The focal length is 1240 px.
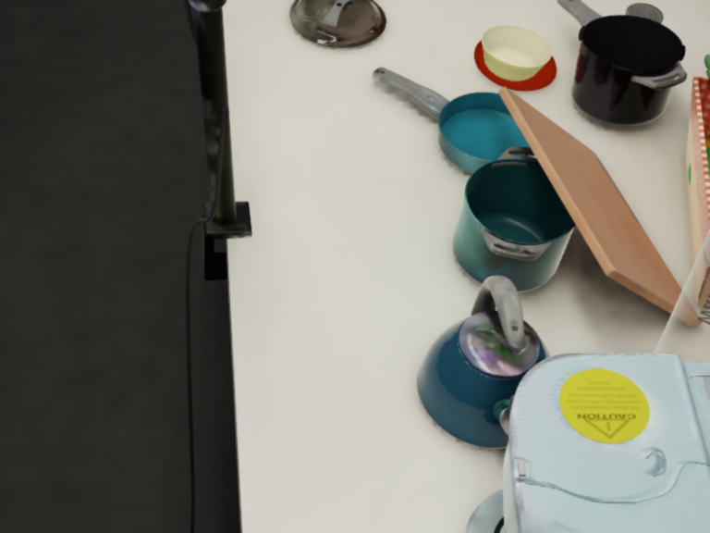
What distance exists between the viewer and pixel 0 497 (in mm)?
1870

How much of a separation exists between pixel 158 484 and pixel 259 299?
82.0 centimetres

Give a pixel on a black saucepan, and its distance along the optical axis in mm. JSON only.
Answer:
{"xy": [622, 58], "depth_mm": 1443}

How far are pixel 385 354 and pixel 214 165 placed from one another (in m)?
0.240

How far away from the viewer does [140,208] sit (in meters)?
2.297

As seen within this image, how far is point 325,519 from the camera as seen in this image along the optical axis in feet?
3.374

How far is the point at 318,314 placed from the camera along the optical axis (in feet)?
3.855

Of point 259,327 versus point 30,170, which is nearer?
point 259,327

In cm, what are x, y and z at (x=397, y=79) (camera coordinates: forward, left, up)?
(138.4, -4.8, 20.9)

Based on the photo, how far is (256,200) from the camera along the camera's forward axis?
1.268 meters

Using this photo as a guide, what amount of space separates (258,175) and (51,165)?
3.817ft

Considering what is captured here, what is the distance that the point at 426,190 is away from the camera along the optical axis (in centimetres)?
130.2

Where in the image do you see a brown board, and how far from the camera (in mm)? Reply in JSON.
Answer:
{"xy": [618, 251], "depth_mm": 1139}

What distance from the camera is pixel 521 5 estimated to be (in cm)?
153.9

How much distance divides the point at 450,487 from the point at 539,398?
217mm

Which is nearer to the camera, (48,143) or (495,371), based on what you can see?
(495,371)

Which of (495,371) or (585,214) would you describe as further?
(585,214)

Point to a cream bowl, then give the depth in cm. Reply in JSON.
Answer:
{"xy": [510, 62], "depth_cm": 145.0}

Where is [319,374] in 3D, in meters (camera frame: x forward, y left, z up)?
(1.128, 0.032, -0.098)

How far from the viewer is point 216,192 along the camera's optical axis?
117.1cm
